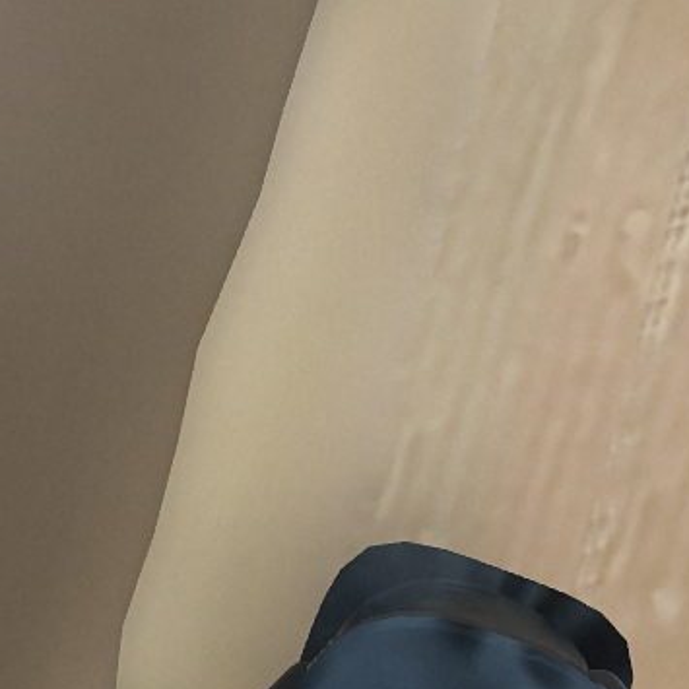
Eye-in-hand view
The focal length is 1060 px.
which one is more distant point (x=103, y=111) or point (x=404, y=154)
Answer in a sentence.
It would be point (x=404, y=154).
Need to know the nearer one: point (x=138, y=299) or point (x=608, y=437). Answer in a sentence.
That's point (x=138, y=299).
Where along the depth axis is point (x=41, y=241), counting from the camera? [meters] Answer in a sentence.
The depth is 0.199 m.
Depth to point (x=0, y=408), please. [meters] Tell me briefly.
0.203 m, roughly.
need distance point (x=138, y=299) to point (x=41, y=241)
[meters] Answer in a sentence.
It's about 0.053 m.
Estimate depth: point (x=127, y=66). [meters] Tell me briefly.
Depth: 0.210 m.
